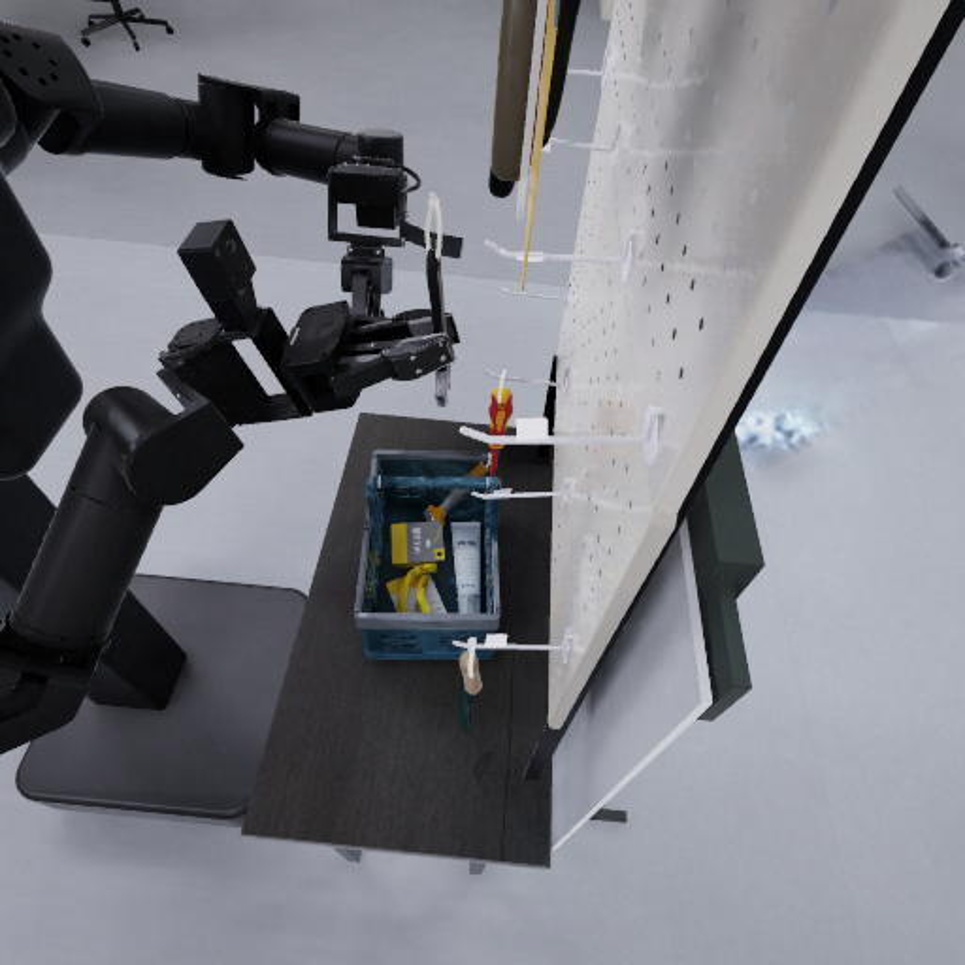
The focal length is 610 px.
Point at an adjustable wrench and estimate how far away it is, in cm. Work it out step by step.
Location: (436, 264)
Edges: (430, 192), (437, 333)
Apparent size = sqrt((437 - 430)^2 + (333 - 192)^2) = 141 px
Actual size: about 10.7 cm
Distance from the camera = focal length * actual size / apparent size = 610 * 10.7 / 141 = 46.3 cm
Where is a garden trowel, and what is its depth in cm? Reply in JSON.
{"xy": [474, 685], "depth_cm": 62.4}
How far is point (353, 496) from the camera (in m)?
1.126
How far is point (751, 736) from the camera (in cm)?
173.7
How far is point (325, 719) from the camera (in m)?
0.888
